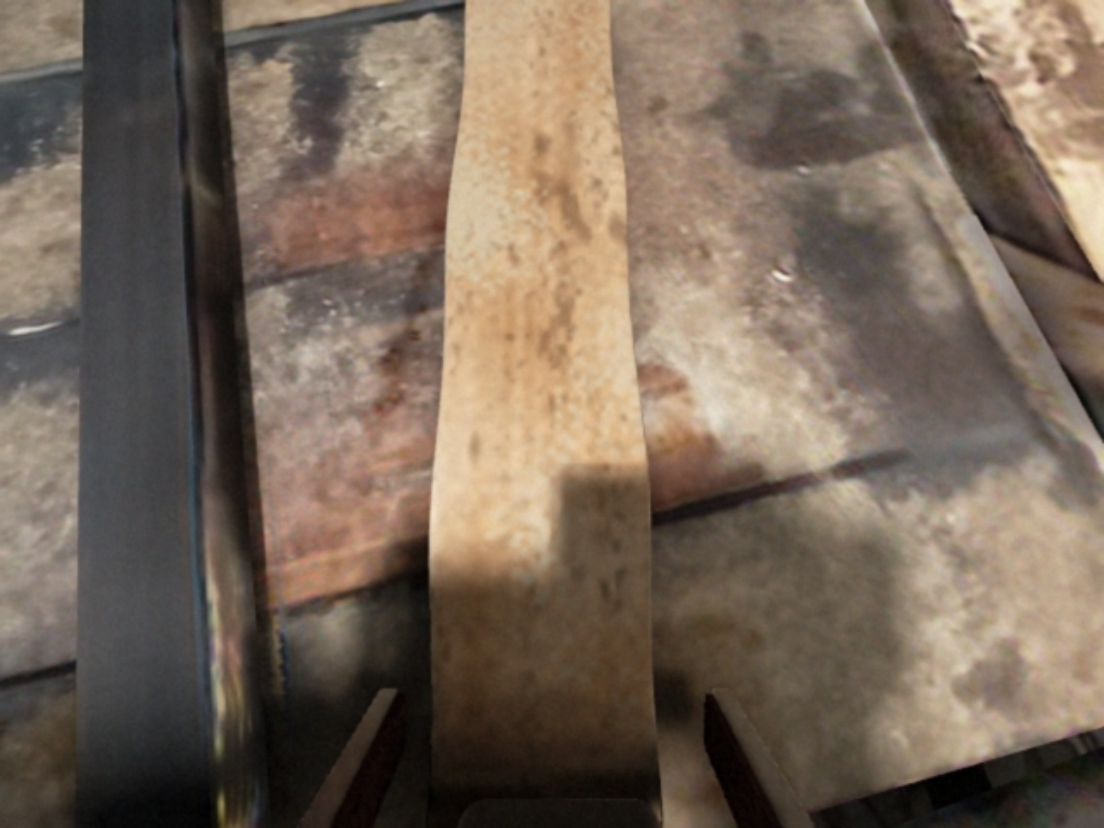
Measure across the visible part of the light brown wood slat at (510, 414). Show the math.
Physical span: about 6.4 cm
Endpoints: (438, 414), (643, 414)
Span in the image = 643 - 438 = 205 px
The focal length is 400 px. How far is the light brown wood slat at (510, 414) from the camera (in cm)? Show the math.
Depth = focal length * physical span / span in the image = 400 * 6.4 / 205 = 12.5 cm
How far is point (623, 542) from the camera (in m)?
0.118
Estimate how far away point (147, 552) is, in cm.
11.7
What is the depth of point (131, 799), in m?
0.105
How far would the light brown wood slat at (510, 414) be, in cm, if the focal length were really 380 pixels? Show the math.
Depth = focal length * physical span / span in the image = 380 * 6.4 / 205 = 11.9 cm
